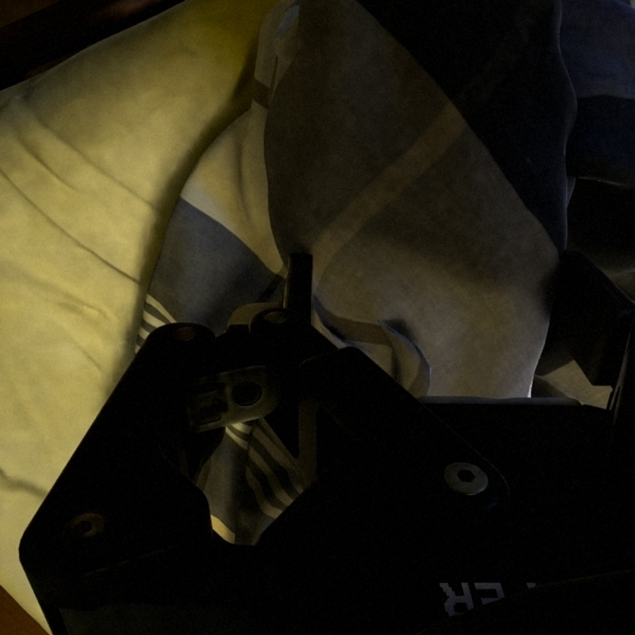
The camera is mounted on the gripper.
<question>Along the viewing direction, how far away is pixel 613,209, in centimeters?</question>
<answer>18.0 centimeters from the camera.</answer>
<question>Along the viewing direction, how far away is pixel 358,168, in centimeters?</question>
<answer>14.4 centimeters from the camera.</answer>
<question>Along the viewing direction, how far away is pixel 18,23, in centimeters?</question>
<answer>42.1 centimeters from the camera.</answer>
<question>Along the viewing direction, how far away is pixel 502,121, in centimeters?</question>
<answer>14.0 centimeters from the camera.</answer>
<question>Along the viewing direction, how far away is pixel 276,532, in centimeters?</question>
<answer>7.7 centimeters from the camera.</answer>
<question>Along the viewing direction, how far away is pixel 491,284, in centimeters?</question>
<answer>15.3 centimeters from the camera.</answer>
